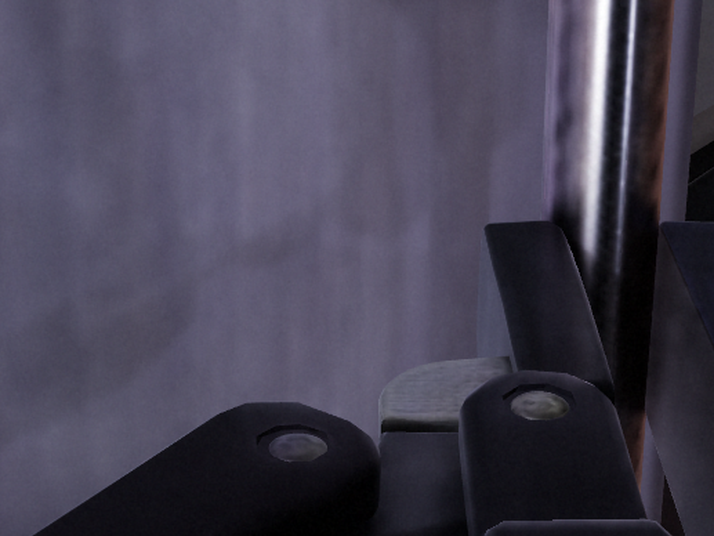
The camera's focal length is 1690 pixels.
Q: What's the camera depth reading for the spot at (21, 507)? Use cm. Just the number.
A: 15.5
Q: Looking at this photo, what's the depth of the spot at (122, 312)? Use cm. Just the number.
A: 15.9
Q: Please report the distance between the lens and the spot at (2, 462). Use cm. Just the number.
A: 15.1
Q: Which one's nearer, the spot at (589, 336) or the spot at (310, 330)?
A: spot at (589, 336)
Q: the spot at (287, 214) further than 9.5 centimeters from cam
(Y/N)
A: Y
